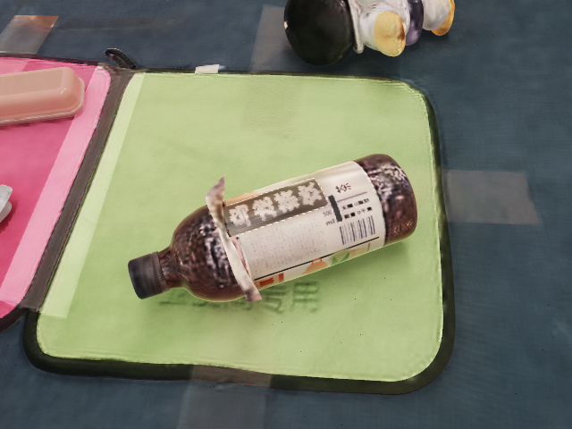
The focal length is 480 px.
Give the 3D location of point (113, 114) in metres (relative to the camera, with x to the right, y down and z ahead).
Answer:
(-0.160, -0.092, 0.442)

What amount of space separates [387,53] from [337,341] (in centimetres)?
25.4

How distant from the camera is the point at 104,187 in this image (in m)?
0.395

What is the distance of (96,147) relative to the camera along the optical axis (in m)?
0.420

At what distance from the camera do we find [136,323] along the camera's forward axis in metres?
0.328

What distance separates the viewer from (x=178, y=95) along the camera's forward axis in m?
0.456

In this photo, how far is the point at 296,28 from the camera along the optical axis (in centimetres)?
44.5

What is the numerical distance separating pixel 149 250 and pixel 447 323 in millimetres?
220

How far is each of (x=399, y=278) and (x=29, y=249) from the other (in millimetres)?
277

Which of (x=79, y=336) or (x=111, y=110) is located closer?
(x=79, y=336)

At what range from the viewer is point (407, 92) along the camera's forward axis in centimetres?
45.2

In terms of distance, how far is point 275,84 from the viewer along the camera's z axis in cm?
46.2

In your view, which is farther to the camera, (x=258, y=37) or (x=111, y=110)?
(x=258, y=37)

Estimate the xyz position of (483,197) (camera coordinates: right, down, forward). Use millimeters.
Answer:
(159, -13, 385)

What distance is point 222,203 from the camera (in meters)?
0.312

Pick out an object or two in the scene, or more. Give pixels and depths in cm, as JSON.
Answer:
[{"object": "long pink block", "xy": [13, 97], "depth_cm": 42.1}, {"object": "dark brown tea bottle", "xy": [362, 217], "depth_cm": 30.6}]

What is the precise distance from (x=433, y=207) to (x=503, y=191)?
0.063 m
